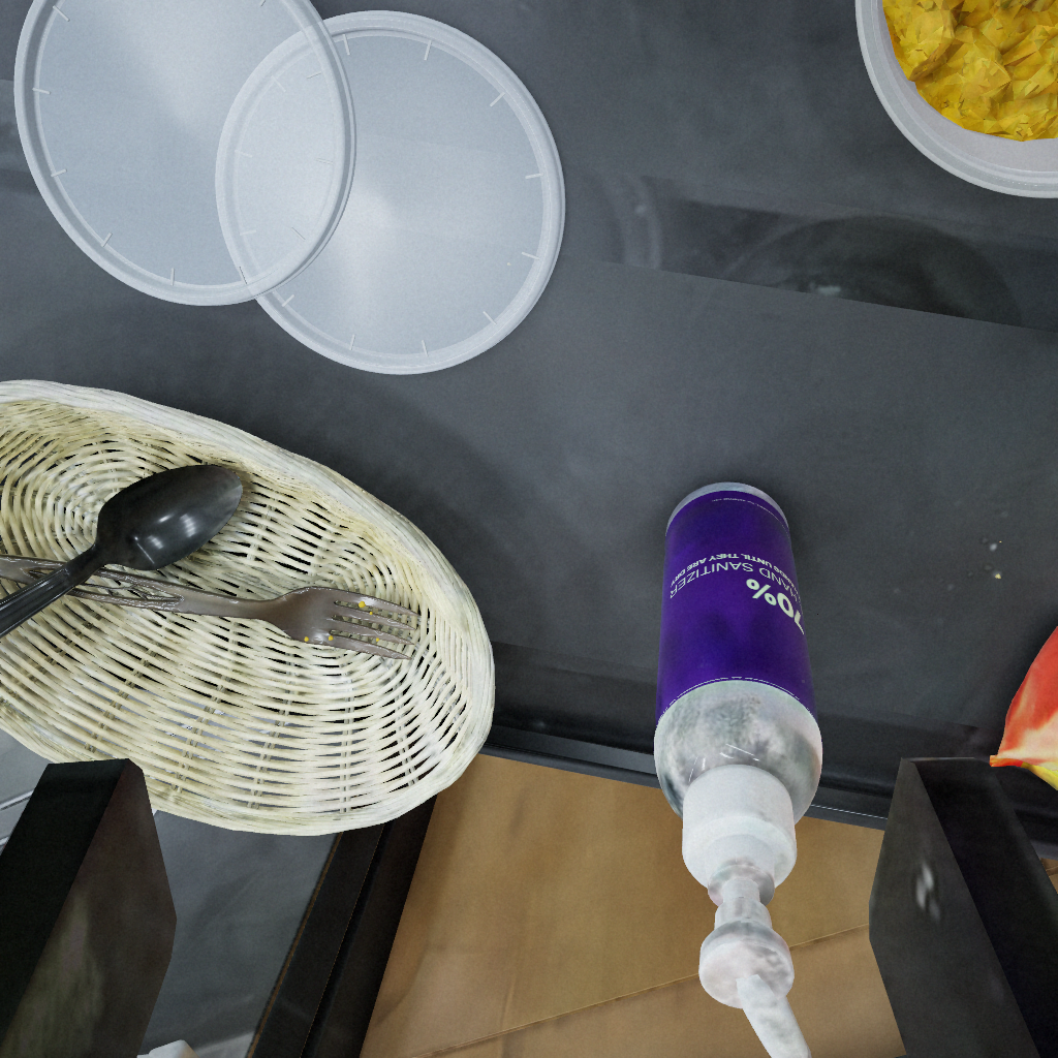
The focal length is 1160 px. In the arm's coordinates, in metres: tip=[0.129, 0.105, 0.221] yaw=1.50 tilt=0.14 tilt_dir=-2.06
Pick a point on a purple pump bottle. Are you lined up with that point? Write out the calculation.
Purple pump bottle: pixel (718, 537)
Where the gripper would land: (647, 174)
Gap right in the image: about 0.031 m
Gap up in the image: about -0.107 m
Image right, in the arm's axes = (cos(yaw), sin(yaw)) = (cos(1.50), sin(1.50)) = (0.071, 0.997)
Image up, in the arm's axes = (-sin(yaw), cos(yaw)) = (-0.997, 0.071)
Move = gap right * image right + gap up * image up = 0.031 * (0.071, 0.997) + (-0.107) * (-0.997, 0.071) = (0.109, 0.023) m
New position = tip + move = (0.129, 0.105) + (0.109, 0.023) = (0.238, 0.128) m
Distance to move = sqrt(0.109^2 + 0.023^2) = 0.111 m
Lined up (within 0.02 m)? 0.111 >= 0.02, so no
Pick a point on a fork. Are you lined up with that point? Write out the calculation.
Fork: pixel (314, 616)
Where the gripper would land: (647, 174)
Gap right in the image: about -0.121 m
Gap up in the image: about -0.168 m
Image right, in the arm's axes = (cos(yaw), sin(yaw)) = (cos(1.50), sin(1.50)) = (0.071, 0.997)
Image up, in the arm's axes = (-sin(yaw), cos(yaw)) = (-0.997, 0.071)
Move = gap right * image right + gap up * image up = -0.121 * (0.071, 0.997) + (-0.168) * (-0.997, 0.071) = (0.159, -0.133) m
New position = tip + move = (0.129, 0.105) + (0.159, -0.133) = (0.288, -0.028) m
Distance to move = sqrt(0.159^2 + (-0.133)^2) = 0.207 m
Lined up (within 0.02 m)? 0.207 >= 0.02, so no
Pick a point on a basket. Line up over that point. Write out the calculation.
Basket: pixel (22, 424)
Where the gripper would land: (647, 174)
Gap right in the image: about -0.219 m
Gap up in the image: about -0.087 m
Image right, in the arm's axes = (cos(yaw), sin(yaw)) = (cos(1.50), sin(1.50)) = (0.071, 0.997)
Image up, in the arm's axes = (-sin(yaw), cos(yaw)) = (-0.997, 0.071)
Move = gap right * image right + gap up * image up = -0.219 * (0.071, 0.997) + (-0.087) * (-0.997, 0.071) = (0.071, -0.225) m
New position = tip + move = (0.129, 0.105) + (0.071, -0.225) = (0.200, -0.120) m
Distance to move = sqrt(0.071^2 + (-0.225)^2) = 0.236 m
Already lined up (within 0.02 m)? 0.236 >= 0.02, so no
